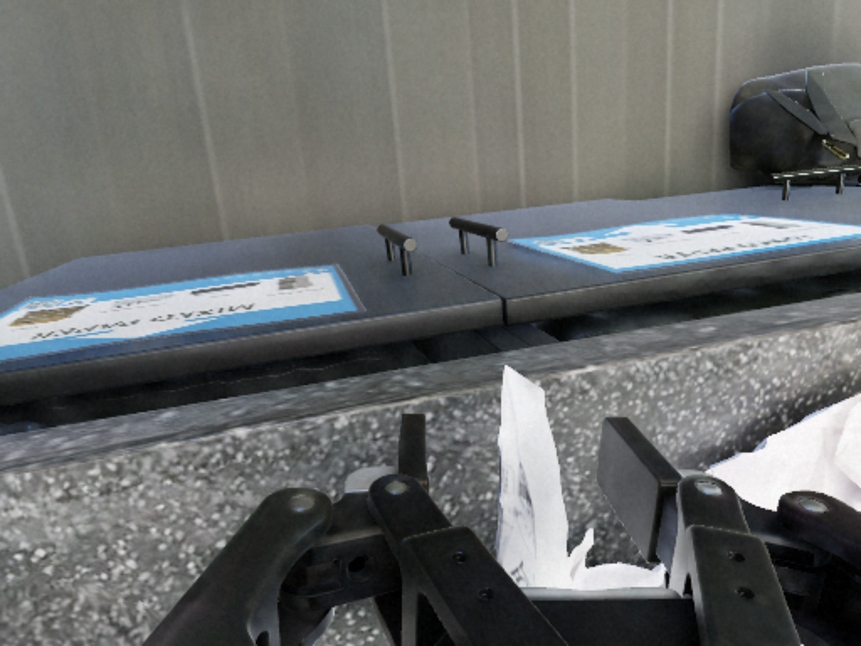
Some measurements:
For the TCP to aim directly at pixel column 483, row 450, the required in-plane correction is 0.003 metres to the left and 0.022 metres down.
Lining the jaws up with pixel column 14, row 566 requires a translation of 0.154 metres to the left and 0.042 metres down.
The lateral offset of pixel column 544, row 428 from the gripper fingertips is 0.013 metres to the right.
Compared with the jaws, the cabinet door at pixel column 202, row 288 is off to the left.
Depth-wise, along the approach, pixel column 544, row 428 lies in front of the fingers by 0.014 metres.
The along-axis distance from the fingertips to pixel column 14, row 566 works out to 0.006 metres.
